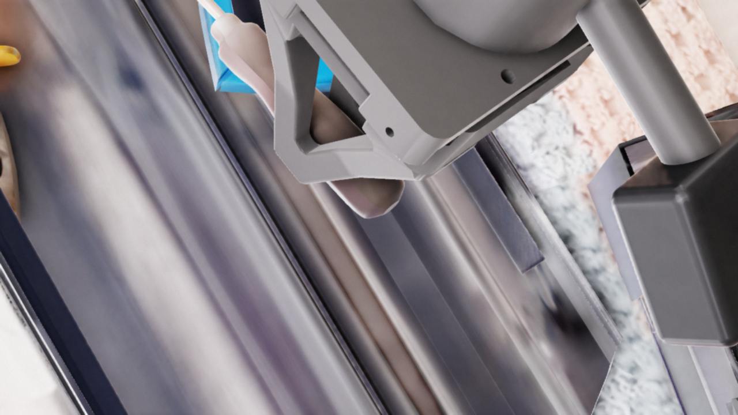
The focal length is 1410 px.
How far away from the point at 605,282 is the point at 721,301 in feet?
0.83

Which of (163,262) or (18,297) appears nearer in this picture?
(18,297)

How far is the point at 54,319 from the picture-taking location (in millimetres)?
448

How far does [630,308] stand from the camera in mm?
572

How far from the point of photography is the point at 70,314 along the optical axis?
1.499 feet

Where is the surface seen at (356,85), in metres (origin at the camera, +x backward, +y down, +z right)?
(-0.347, -0.030, -0.003)

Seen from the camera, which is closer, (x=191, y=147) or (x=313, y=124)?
(x=313, y=124)

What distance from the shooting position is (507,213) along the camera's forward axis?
1.813 feet

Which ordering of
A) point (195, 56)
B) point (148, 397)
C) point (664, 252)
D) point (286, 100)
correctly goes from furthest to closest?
point (195, 56) > point (148, 397) > point (286, 100) > point (664, 252)

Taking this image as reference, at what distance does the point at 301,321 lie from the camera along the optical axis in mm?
538

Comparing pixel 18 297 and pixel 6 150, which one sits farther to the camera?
pixel 6 150

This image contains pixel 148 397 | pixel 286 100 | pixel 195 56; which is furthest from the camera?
pixel 195 56

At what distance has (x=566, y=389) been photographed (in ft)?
1.76

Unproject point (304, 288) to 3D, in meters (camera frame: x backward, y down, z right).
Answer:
(-0.538, 0.031, -0.025)

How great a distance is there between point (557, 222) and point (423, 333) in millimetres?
73

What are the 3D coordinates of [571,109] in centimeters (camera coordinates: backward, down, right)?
(-58.8, -4.1, 8.4)

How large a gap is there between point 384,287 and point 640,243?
24.7 cm

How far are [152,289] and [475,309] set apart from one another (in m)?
0.13

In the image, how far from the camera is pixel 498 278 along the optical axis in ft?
1.78

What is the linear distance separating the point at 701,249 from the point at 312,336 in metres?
0.24

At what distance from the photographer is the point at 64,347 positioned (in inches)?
17.49

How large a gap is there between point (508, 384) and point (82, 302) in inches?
6.65

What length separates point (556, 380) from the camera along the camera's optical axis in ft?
1.76
